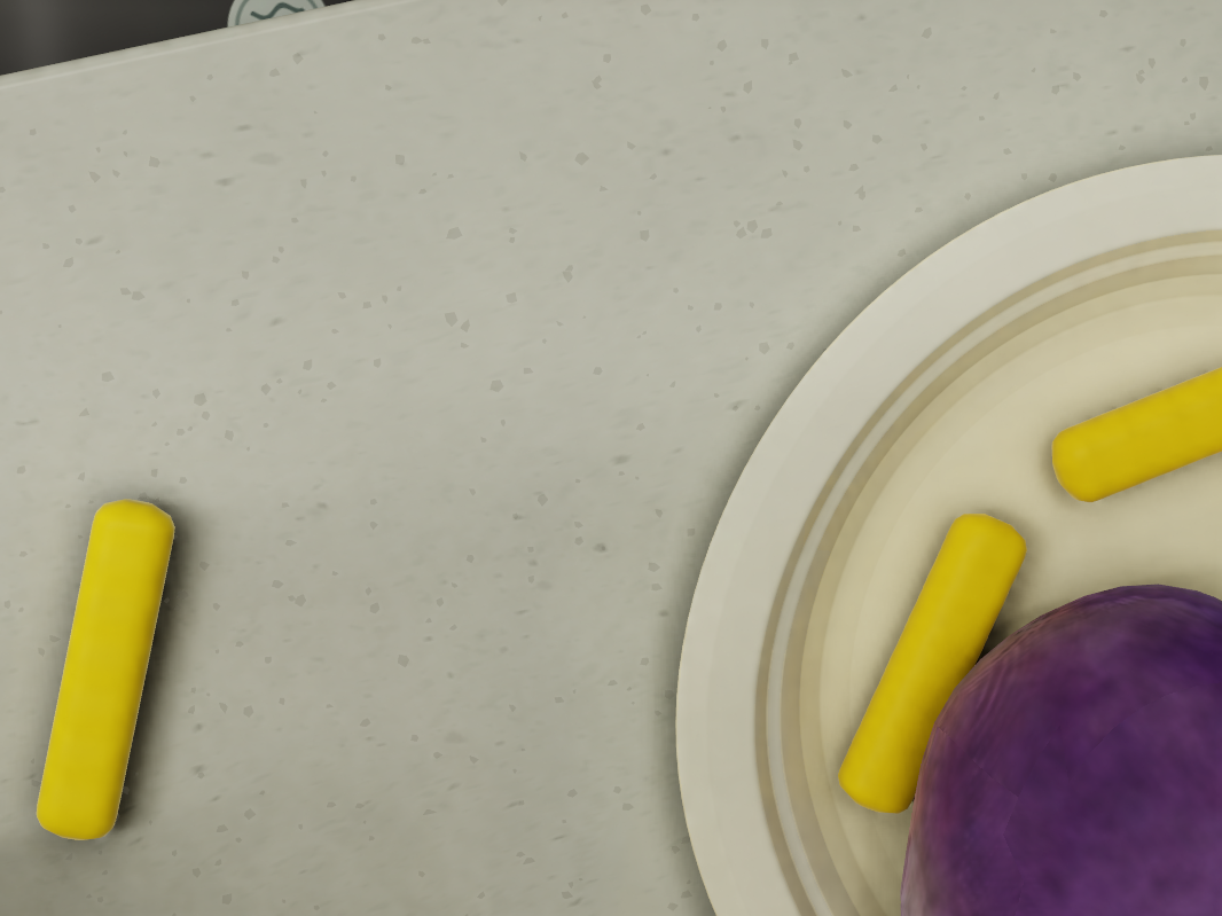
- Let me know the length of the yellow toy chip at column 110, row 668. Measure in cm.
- 5 centimetres
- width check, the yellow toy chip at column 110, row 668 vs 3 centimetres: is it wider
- no
